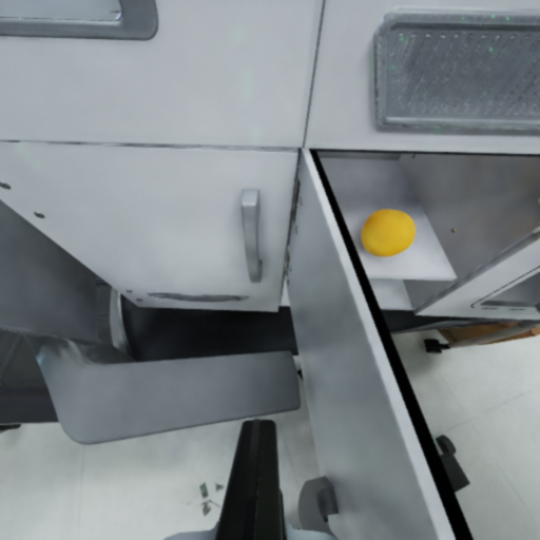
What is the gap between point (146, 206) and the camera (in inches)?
7.49

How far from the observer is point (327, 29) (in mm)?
99

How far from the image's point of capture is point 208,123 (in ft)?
0.439

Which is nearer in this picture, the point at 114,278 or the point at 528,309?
the point at 114,278

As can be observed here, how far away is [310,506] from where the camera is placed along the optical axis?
0.437 feet

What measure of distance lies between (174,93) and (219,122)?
0.027 meters

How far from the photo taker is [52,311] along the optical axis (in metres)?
0.228

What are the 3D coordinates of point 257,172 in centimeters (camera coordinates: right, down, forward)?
(-0.9, -7.1, 16.0)

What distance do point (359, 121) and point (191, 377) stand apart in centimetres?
24.3

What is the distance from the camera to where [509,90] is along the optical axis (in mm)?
114

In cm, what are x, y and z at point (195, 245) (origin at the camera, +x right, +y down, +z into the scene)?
(-8.0, -2.7, 23.5)

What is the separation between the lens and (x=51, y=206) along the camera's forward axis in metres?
0.194

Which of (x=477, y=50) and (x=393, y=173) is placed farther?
(x=393, y=173)

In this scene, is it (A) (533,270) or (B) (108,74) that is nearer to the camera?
(B) (108,74)

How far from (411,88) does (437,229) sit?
0.959ft

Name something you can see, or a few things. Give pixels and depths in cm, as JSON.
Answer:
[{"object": "cupboard door", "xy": [213, 233], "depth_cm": 21.8}, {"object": "yellow ball", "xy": [387, 242], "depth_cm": 27.8}]

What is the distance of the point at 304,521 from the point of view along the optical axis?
119mm

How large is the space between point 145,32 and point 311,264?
14.6cm
